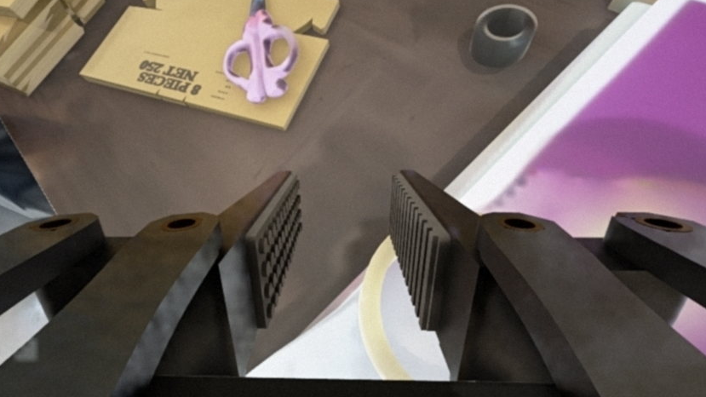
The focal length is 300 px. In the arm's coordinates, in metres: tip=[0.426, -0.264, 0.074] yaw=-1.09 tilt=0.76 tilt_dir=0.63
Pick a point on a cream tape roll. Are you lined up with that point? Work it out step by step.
Cream tape roll: at (370, 284)
Where the gripper would land if it went straight down: (367, 275)
Offset right in the picture ~ 0.007 m
Offset up in the picture ~ -0.021 m
Picture right, in the arm's axes = (cos(yaw), sin(yaw)) = (cos(-1.09), sin(-1.09)) = (0.462, -0.887)
Picture up, in the arm's axes = (-sin(yaw), cos(yaw)) = (0.887, 0.462)
Move = offset right * picture right + offset up * picture up = 0.007 * (0.462, -0.887) + (-0.021) * (0.887, 0.462) = (-0.015, -0.016) m
New position = tip + move = (0.426, -0.264) + (-0.015, -0.016) = (0.411, -0.280) m
Length of the move = sqrt((-0.015)**2 + (-0.016)**2) = 0.022 m
Lined up (within 0.02 m)? 0.022 >= 0.02, so no
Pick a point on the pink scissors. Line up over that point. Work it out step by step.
Pink scissors: at (259, 18)
Where the gripper would land if it went straight down: (367, 275)
Offset right in the picture ~ -0.099 m
Offset up in the picture ~ 0.255 m
Picture right, in the arm's axes = (cos(yaw), sin(yaw)) = (cos(-1.09), sin(-1.09)) = (0.462, -0.887)
Picture up, in the arm's axes = (-sin(yaw), cos(yaw)) = (0.887, 0.462)
Move = offset right * picture right + offset up * picture up = -0.099 * (0.462, -0.887) + 0.255 * (0.887, 0.462) = (0.180, 0.206) m
New position = tip + move = (0.426, -0.264) + (0.180, 0.206) = (0.606, -0.058) m
Length of the move = sqrt(0.180**2 + 0.206**2) = 0.274 m
Lined up already (within 0.02 m)? 0.274 >= 0.02, so no
